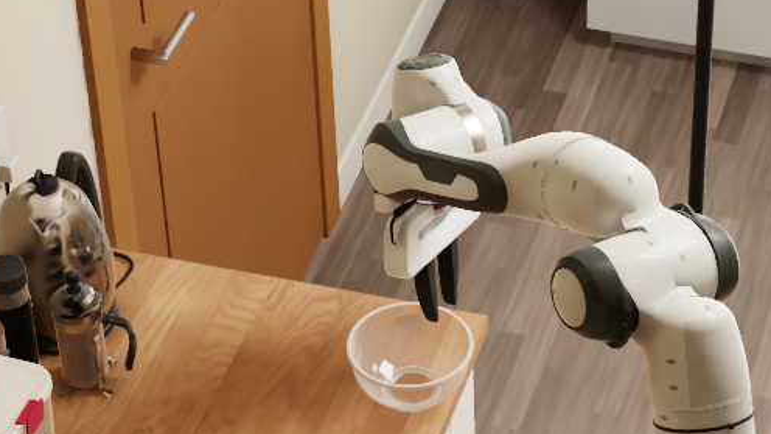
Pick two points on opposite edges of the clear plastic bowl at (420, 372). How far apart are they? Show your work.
Physical size: about 15.9 cm
Edges: (357, 381), (467, 326)
Size in the image = sqrt((467 - 357)^2 + (381 - 326)^2) = 123 px
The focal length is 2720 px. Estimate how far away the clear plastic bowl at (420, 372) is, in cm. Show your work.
Distance = focal length * physical size / size in the image = 2720 * 15.9 / 123 = 351.6 cm
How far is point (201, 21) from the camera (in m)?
4.21
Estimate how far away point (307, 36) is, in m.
4.77
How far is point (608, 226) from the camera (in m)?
3.01
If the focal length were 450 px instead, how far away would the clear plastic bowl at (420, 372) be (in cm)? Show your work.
Distance = focal length * physical size / size in the image = 450 * 15.9 / 123 = 58.2 cm
